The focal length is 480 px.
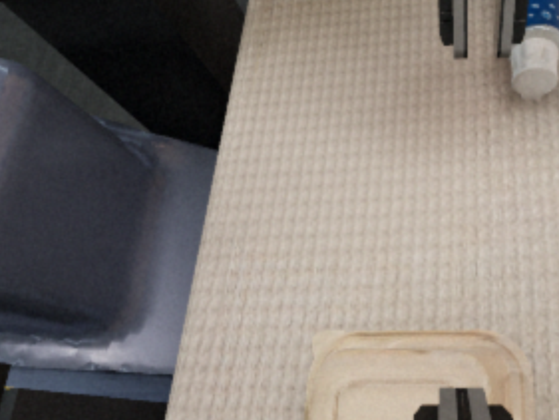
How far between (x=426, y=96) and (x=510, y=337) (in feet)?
0.580

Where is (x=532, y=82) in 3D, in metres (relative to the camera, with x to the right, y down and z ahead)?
(0.163, -0.082, 0.279)

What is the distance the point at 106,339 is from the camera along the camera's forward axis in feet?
1.817

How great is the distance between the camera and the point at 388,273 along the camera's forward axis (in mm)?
286

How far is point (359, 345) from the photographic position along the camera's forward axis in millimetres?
271

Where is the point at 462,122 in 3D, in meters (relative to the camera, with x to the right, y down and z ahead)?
(0.128, -0.059, 0.310)

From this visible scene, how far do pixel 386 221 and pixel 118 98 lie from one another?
481 millimetres

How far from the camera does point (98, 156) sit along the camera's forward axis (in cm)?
55.9

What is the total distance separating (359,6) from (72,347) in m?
0.415

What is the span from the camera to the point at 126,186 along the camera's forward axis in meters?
0.588

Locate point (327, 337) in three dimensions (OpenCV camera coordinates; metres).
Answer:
(0.034, 0.076, 0.285)

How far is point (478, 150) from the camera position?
0.970 ft

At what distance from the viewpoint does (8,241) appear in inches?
18.35

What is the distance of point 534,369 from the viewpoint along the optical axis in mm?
226

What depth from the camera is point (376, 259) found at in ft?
0.963
